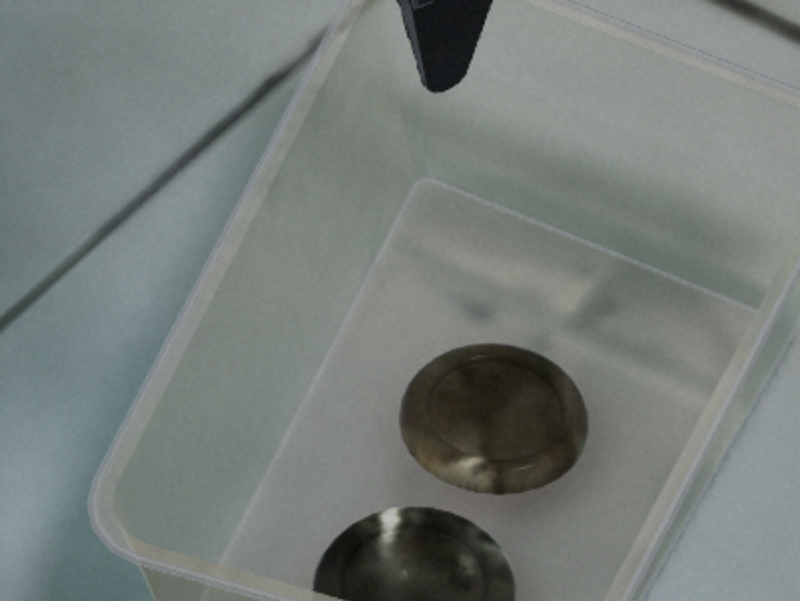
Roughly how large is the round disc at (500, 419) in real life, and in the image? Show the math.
True span ≈ 4.3 cm
Opposite edges: (399, 419), (588, 419)
Span in pixels = 588 - 399 = 189 px
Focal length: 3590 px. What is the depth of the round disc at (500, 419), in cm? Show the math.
Depth = focal length · true span / span in pixels = 3590 · 4.3 / 189 = 81.7 cm
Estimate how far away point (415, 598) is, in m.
0.77
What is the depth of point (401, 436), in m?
0.81
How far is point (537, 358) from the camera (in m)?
0.82
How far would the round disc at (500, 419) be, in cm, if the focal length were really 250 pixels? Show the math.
Depth = focal length · true span / span in pixels = 250 · 4.3 / 189 = 5.7 cm
